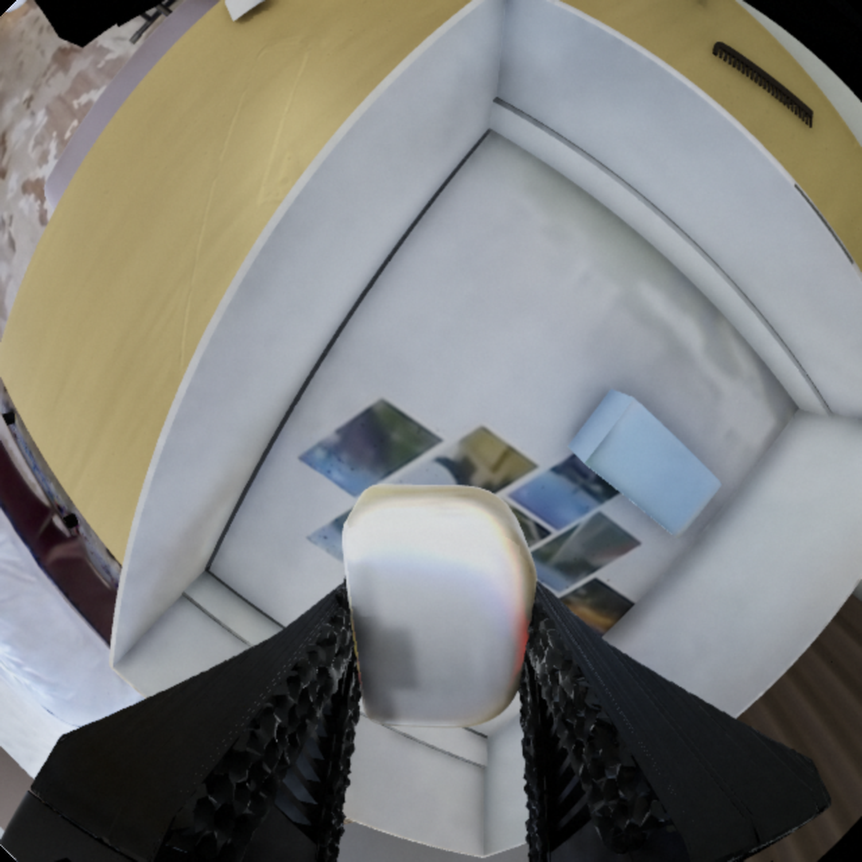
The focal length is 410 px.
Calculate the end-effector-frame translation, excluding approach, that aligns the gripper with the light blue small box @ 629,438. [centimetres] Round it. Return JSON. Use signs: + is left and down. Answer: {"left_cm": -7, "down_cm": -1}
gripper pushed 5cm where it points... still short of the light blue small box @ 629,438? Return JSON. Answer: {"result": true}
